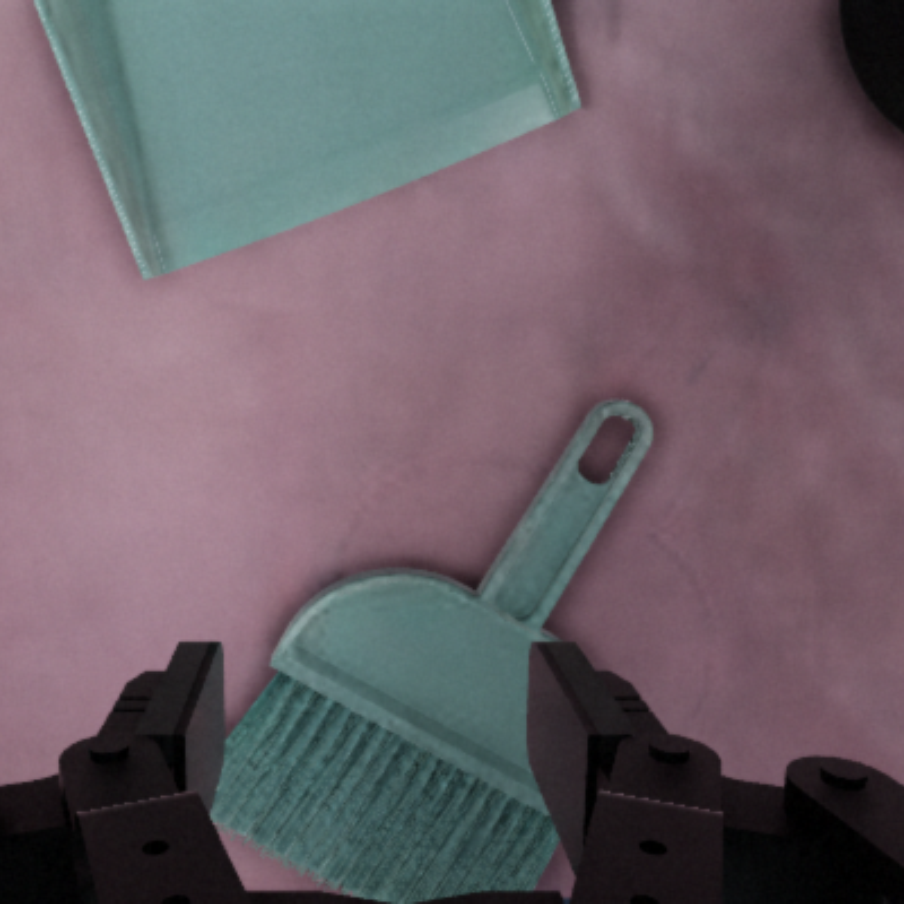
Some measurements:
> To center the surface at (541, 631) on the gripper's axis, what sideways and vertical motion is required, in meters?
Move 0.060 meters right and 0.046 meters down.
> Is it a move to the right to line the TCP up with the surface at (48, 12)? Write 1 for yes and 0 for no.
0
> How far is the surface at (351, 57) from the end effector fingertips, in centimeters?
I estimate 21.5 centimeters.
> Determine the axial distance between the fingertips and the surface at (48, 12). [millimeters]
I'd say 146 millimeters.
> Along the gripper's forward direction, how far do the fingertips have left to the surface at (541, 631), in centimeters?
Roughly 15.8 centimeters ahead of the tips.
